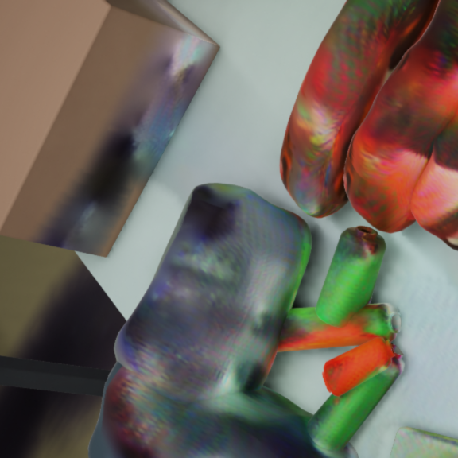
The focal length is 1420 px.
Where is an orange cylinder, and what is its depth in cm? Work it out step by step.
Position in the image: (365, 366)
Endpoints: (324, 383), (392, 349)
Size in the image = √((392 - 324)² + (383 - 349)²) = 76 px
Physical size ≈ 8.8 cm
Depth = focal length · physical size / size in the image = 1420 · 8.8 / 76 = 164.4 cm
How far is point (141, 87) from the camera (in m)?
1.913
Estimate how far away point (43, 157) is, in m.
1.883
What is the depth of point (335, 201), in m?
1.687
